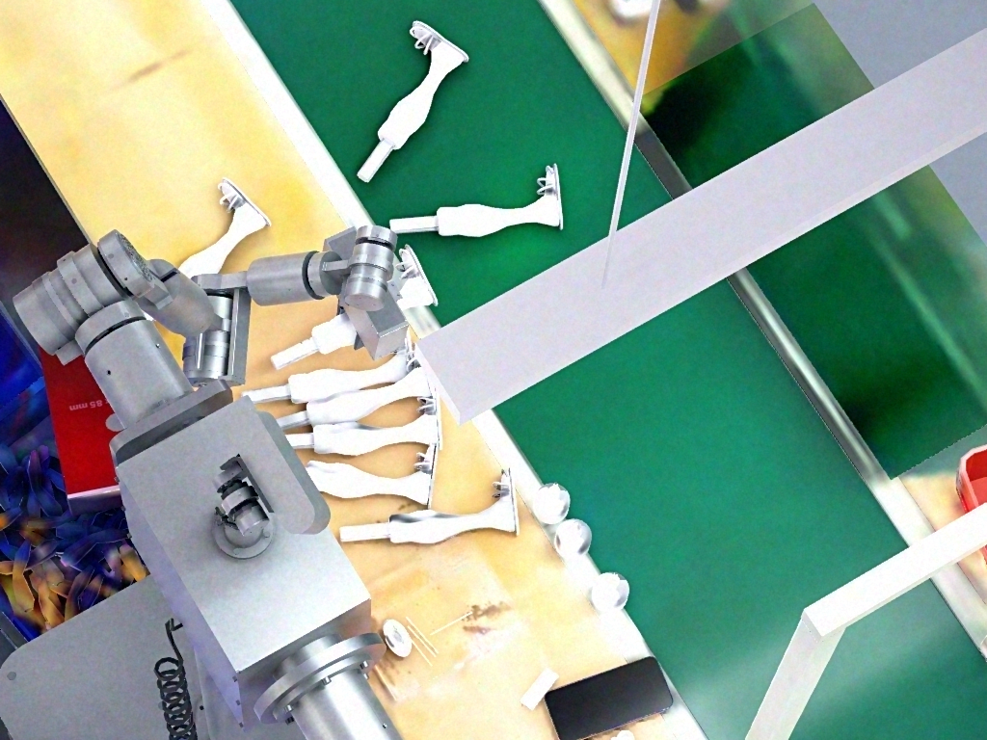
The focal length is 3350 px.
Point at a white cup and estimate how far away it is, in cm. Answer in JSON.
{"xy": [395, 638], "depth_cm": 432.7}
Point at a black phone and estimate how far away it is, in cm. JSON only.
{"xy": [608, 710], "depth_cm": 431.0}
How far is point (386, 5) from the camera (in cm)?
465.5
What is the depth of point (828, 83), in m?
4.629
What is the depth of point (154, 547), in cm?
385.9
